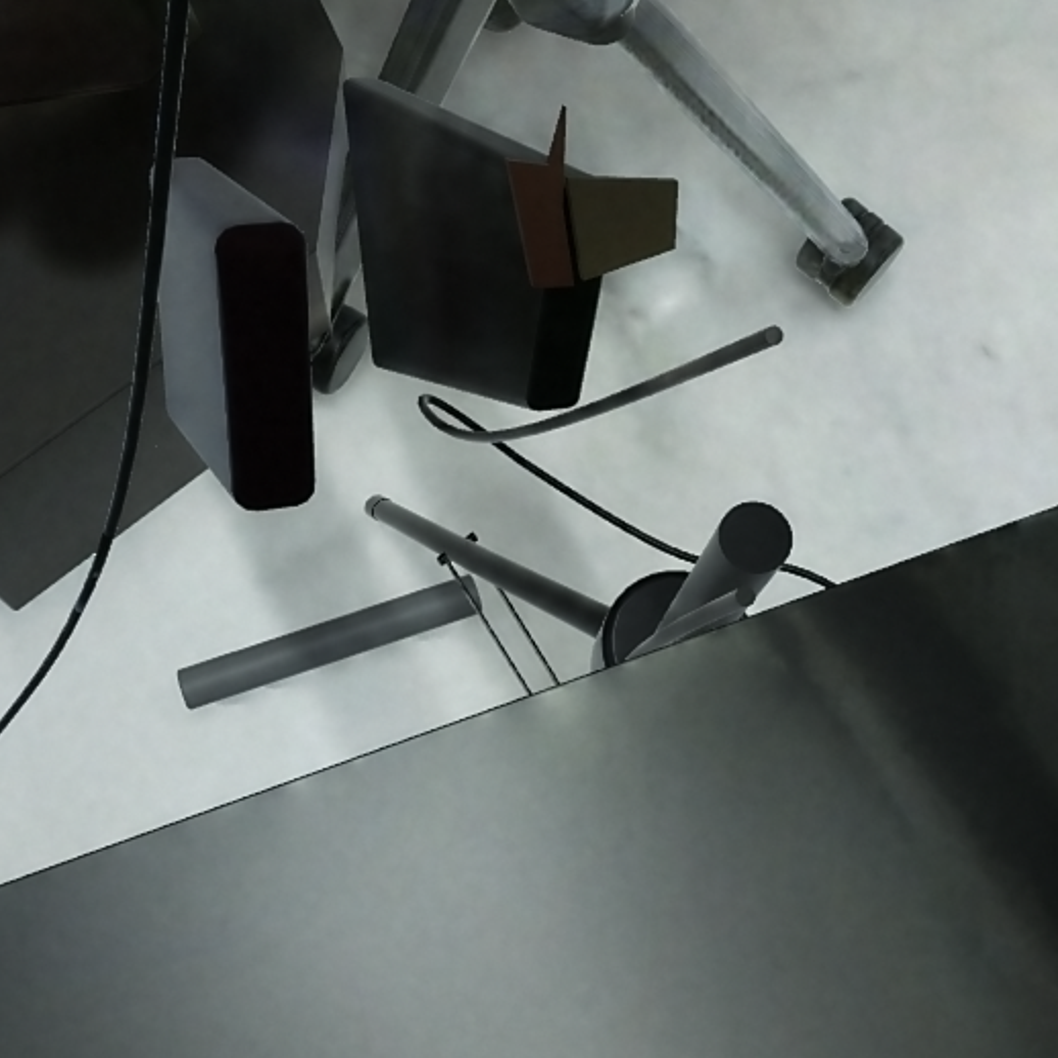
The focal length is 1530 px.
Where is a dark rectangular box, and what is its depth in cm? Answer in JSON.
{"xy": [438, 270], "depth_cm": 70.4}
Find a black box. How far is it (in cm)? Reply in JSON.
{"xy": [258, 293], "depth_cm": 49.5}
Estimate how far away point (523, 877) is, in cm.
29.0
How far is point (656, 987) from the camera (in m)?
0.285
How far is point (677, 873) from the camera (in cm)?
29.2
